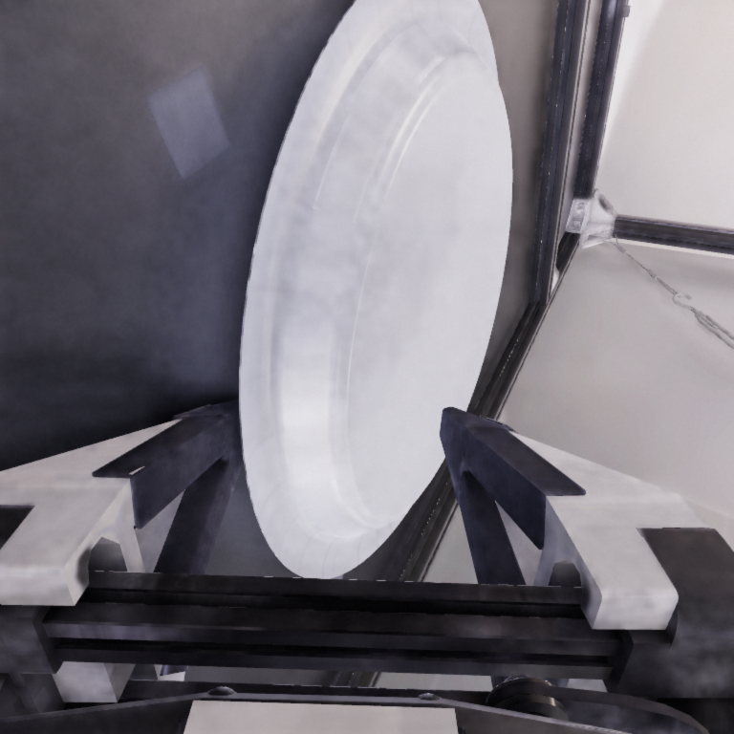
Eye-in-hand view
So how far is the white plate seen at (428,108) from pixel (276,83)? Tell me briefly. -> Somewhere around 2.0 in.
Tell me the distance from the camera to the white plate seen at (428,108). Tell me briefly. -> Its depth is about 6.5 in.
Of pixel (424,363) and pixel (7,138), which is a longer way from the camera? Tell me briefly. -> The more distant is pixel (424,363).
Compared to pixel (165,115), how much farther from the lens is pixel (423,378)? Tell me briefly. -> Approximately 4.5 in.
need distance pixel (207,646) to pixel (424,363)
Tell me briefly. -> It comes to 6.3 in.
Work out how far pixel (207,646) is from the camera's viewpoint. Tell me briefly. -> It's about 3.2 in away.
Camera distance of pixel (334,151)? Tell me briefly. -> It's roughly 5.8 in from the lens.
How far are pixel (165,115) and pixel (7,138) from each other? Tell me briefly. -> Roughly 1.4 in.
